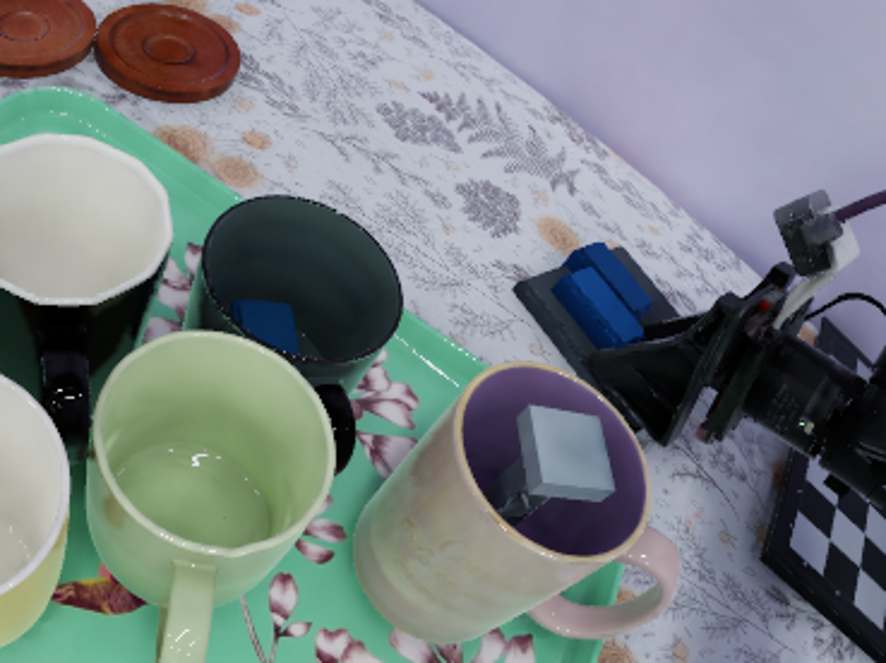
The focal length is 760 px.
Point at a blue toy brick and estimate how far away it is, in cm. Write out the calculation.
Position in the image: (599, 253)
Edge pixels: (577, 249), (652, 306)
Apparent size = sqrt((652 - 577)^2 + (306 - 249)^2) = 94 px
Actual size: about 6.7 cm
Depth = focal length * actual size / apparent size = 760 * 6.7 / 94 = 54.2 cm
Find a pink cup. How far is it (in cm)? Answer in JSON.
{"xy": [483, 568], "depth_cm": 26.5}
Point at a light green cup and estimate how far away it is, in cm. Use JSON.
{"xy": [193, 464], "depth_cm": 32.8}
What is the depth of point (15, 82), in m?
0.425
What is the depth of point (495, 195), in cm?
57.9
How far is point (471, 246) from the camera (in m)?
0.528
